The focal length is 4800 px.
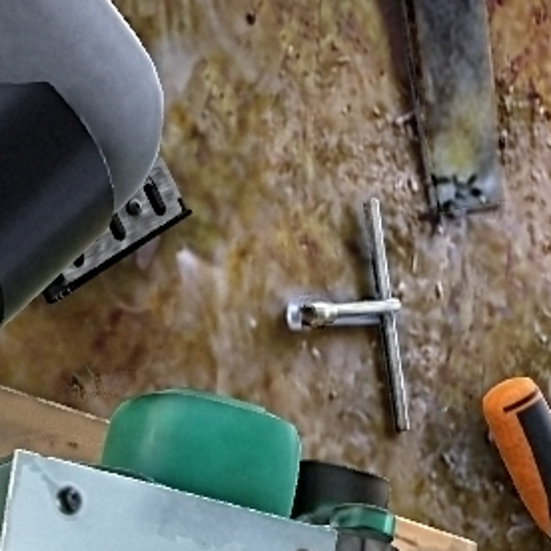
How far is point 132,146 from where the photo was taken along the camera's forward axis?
1603 mm

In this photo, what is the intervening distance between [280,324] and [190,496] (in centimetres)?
23.9

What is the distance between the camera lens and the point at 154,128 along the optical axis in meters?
1.61

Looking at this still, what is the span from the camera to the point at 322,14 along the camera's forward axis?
88.81 inches

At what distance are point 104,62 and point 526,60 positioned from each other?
2.472 feet

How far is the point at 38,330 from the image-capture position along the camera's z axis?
7.007ft

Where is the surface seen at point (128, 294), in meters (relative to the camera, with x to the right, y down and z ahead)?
(-0.066, 0.009, 2.167)

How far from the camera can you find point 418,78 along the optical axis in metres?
2.28

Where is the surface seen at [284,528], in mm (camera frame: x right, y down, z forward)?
(4, 105, 2008)

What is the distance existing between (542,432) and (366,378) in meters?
0.09

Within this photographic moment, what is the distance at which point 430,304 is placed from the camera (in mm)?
2269

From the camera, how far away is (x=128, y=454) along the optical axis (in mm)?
2017

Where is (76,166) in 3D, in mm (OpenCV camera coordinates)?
(-65, -36, 1582)

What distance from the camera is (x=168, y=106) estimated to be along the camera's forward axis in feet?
7.20

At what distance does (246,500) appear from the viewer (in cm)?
201.8
